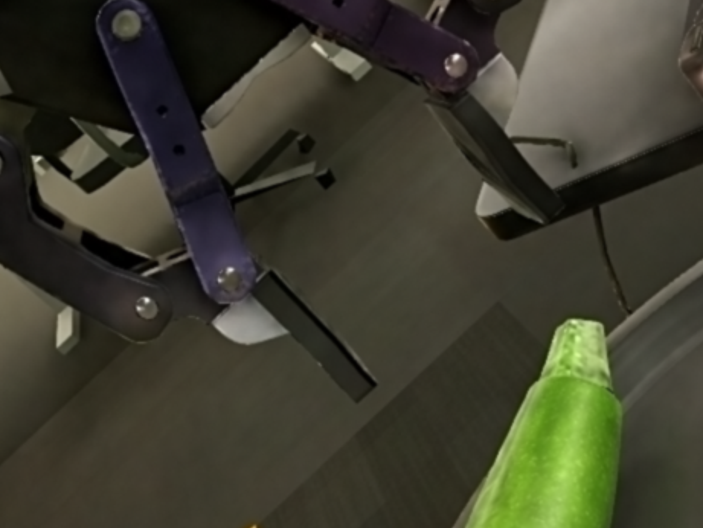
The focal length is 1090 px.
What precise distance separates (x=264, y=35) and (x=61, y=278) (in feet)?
0.219

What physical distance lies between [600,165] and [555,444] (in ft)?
0.703

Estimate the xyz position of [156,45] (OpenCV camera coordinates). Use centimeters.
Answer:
(-4.0, -4.4, 22.1)

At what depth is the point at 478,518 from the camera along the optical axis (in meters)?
0.343

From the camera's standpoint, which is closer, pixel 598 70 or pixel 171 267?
pixel 171 267

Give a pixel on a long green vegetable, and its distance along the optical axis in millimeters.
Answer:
(555, 495), 336 millimeters

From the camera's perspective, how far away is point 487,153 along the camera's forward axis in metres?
0.247

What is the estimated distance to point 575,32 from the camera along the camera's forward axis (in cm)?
65.6

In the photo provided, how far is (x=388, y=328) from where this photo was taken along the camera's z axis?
222.4cm

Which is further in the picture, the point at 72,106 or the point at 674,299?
the point at 674,299

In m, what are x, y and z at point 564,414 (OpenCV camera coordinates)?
(0.070, 0.049, 0.356)

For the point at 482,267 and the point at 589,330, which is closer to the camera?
the point at 589,330

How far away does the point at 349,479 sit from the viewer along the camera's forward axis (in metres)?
1.939

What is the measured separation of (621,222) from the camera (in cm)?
190.9

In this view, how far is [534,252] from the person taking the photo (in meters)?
2.039

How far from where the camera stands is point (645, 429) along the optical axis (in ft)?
1.244

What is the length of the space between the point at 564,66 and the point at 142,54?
0.450 meters

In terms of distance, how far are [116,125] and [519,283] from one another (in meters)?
1.805
